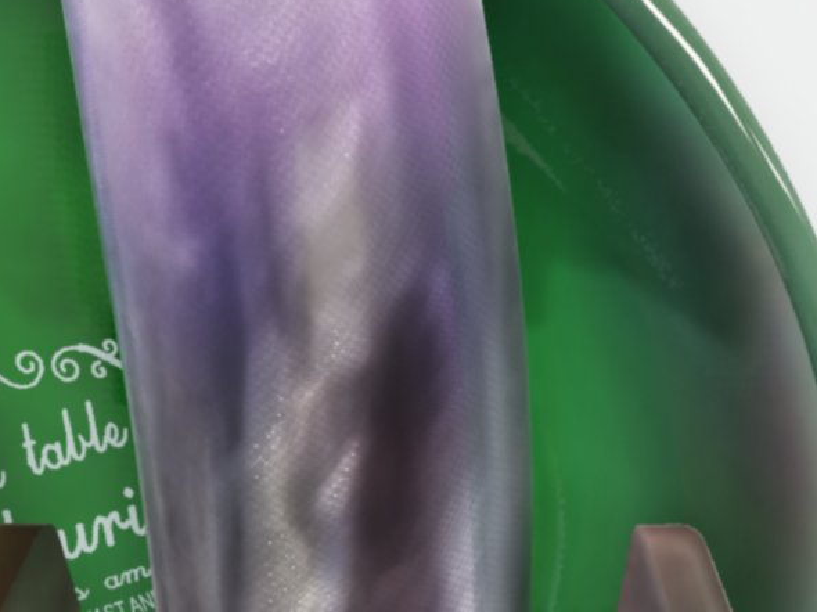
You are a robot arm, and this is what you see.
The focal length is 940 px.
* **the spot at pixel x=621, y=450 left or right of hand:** right
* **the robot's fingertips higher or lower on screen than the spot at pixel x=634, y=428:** lower
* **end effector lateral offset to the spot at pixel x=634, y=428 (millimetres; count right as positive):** +39
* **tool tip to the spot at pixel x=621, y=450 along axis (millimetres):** 28
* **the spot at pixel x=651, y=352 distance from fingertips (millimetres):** 49
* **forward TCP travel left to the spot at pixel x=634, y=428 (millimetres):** 28
